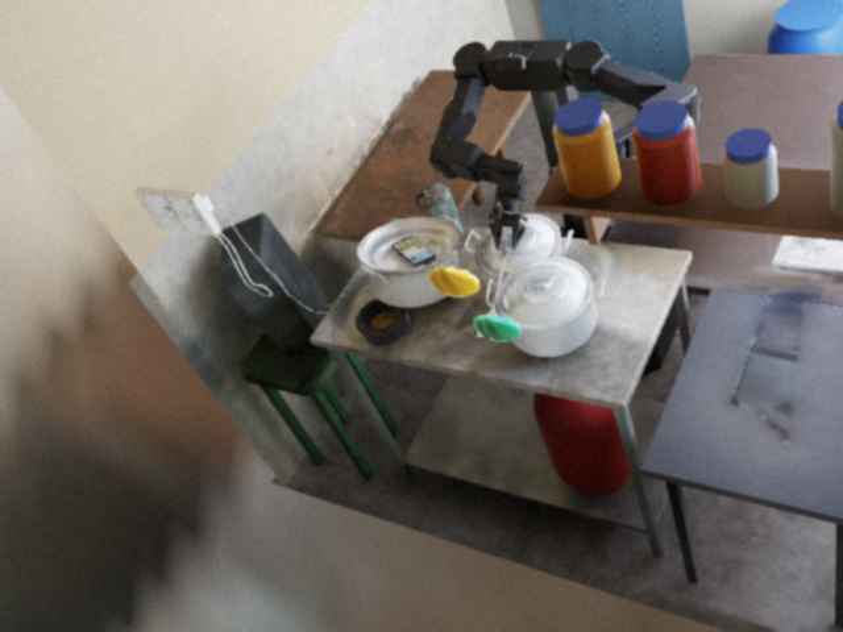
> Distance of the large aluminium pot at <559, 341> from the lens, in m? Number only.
2.47
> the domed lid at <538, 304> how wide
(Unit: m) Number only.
0.27
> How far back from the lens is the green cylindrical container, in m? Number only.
2.95
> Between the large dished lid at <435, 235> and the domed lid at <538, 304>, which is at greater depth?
large dished lid
